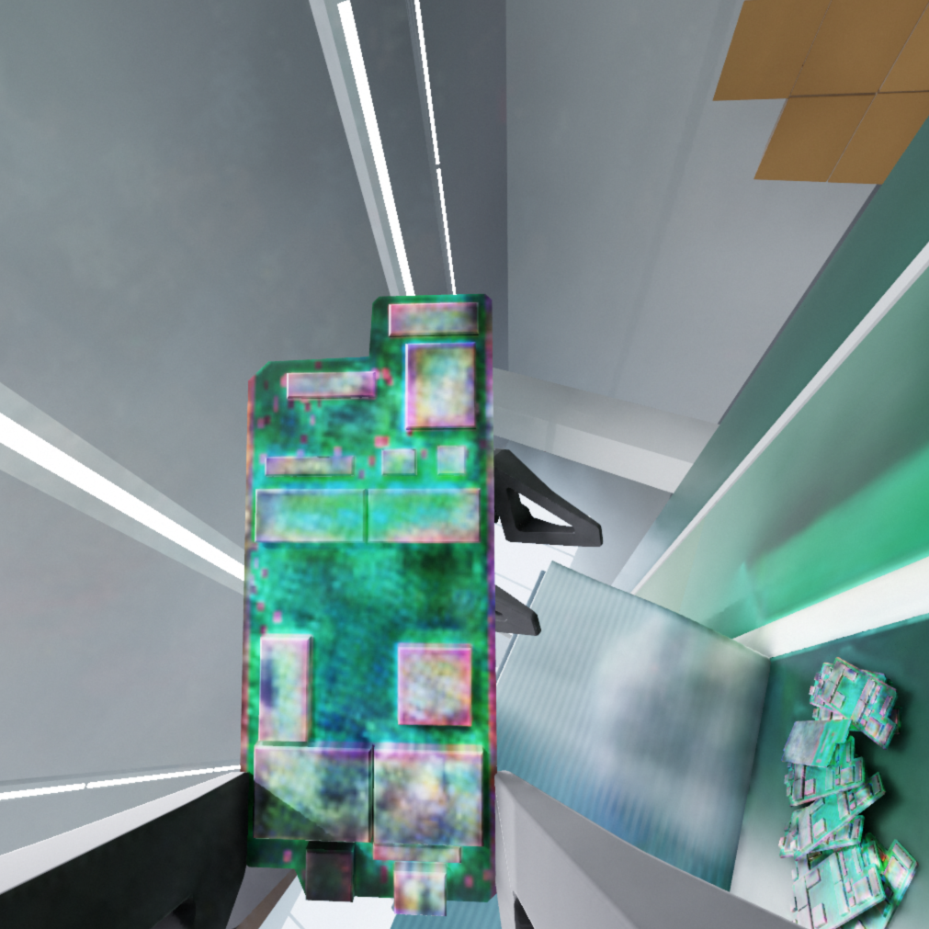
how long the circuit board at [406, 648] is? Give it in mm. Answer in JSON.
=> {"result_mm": 82}
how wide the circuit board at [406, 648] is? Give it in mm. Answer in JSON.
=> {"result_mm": 39}
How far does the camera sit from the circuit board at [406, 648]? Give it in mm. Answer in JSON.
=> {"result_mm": 60}
